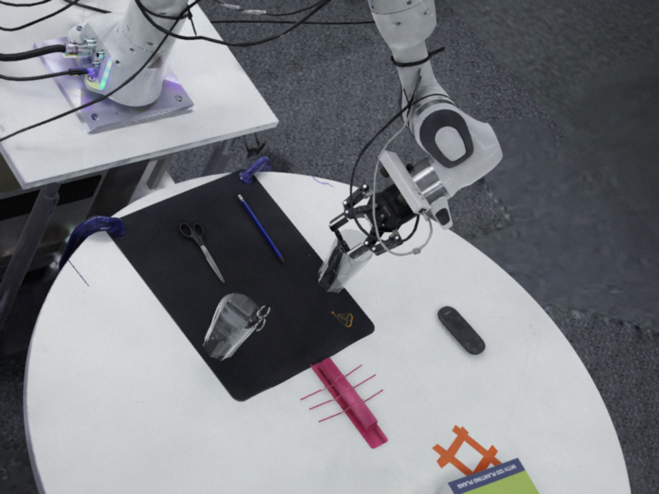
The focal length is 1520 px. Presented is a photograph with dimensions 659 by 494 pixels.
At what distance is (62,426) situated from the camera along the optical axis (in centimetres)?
255.4

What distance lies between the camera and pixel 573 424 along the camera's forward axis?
301.7 cm

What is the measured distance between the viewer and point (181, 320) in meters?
2.783

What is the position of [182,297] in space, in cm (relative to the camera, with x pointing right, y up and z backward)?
(-27.2, -9.3, -281.5)

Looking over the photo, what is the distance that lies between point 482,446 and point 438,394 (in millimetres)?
129

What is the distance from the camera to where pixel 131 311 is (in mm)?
2753

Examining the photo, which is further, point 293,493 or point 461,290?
point 461,290

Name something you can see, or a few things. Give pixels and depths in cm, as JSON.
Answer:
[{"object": "purple-blue curved tube", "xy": [243, 178], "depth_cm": 304.7}]

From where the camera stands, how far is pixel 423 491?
9.091 feet

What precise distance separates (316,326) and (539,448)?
49.3 centimetres

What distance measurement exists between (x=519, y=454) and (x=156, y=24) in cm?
105.8

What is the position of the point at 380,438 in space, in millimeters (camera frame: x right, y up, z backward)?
(93, -352, -2802)

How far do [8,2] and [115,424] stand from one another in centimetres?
91.8

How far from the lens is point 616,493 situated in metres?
2.954

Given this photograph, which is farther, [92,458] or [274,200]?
[274,200]

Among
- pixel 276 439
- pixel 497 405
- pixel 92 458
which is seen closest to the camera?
pixel 92 458

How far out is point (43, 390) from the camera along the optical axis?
8.467 feet

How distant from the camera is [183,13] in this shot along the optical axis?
2.790 metres
